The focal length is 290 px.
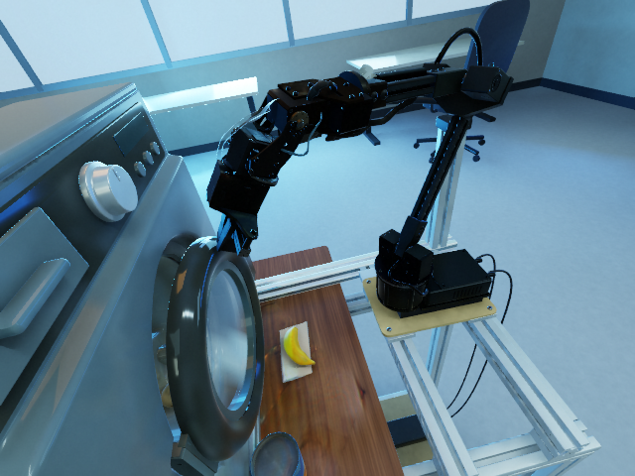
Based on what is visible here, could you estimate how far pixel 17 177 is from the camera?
174 millimetres

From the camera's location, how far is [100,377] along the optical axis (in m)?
0.180

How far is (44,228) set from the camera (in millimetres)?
176

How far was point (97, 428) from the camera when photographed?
169mm

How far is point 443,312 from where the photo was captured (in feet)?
1.784

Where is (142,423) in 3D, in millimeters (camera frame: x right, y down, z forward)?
(-124, 131, 208)

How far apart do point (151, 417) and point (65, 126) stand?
227 mm

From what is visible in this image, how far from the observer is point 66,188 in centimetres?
20.7

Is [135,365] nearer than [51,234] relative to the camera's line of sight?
No

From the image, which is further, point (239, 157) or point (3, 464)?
point (239, 157)

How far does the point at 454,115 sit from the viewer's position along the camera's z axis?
1.356 feet

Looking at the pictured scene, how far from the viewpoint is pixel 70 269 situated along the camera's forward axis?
0.620 feet

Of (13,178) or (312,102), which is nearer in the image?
(13,178)

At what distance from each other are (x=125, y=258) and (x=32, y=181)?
0.266 feet

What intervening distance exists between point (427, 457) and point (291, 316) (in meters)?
0.692

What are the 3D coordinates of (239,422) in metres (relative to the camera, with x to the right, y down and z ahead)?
(-0.088, 0.209, 0.332)

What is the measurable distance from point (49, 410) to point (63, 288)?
67mm

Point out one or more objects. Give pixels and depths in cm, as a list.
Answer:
- washing machine door (227, 377): 35.3 cm
- yellow banana (291, 335): 57.5 cm
- washing machine dial (97, 180): 22.5 cm
